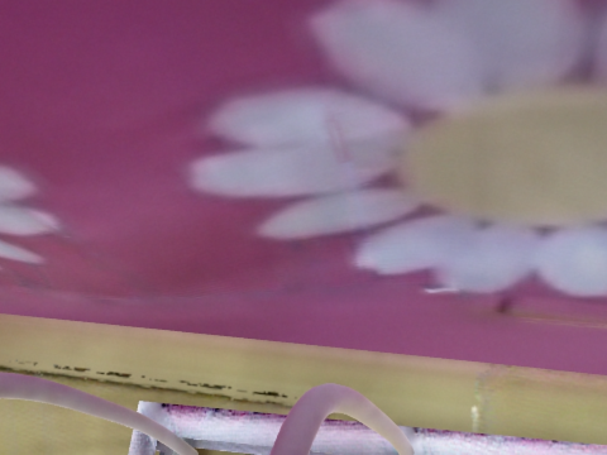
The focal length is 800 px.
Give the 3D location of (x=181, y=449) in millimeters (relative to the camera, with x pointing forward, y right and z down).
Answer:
(269, -41, 75)

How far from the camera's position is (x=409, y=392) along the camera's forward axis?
0.329 meters

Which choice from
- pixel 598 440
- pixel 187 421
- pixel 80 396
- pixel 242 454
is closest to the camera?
pixel 80 396

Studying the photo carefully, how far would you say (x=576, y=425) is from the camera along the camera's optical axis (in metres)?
0.313

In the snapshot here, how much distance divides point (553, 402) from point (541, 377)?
0.035 feet

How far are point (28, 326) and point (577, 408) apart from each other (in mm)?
242

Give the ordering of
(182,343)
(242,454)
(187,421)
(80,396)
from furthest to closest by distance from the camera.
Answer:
(182,343) → (242,454) → (187,421) → (80,396)

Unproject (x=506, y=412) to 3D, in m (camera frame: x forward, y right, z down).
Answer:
(0.319, 0.080, 0.073)

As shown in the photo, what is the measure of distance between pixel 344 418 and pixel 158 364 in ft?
0.282

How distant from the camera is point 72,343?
0.364 metres

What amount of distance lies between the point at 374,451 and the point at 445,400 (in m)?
0.084

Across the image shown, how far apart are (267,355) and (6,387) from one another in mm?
212

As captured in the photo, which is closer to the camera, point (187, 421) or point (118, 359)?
point (187, 421)

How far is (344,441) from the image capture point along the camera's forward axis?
0.827 ft

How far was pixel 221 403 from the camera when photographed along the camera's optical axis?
341mm

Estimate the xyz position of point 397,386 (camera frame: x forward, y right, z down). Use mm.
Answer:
(331, 39, 65)

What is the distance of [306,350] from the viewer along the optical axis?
0.344 metres

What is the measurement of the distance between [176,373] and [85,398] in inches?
6.90

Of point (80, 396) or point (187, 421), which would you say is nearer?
point (80, 396)

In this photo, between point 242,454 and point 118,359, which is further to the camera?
point 118,359

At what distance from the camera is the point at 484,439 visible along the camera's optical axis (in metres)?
0.244

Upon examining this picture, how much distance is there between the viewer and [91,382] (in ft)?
1.165

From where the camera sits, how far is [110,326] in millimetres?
364
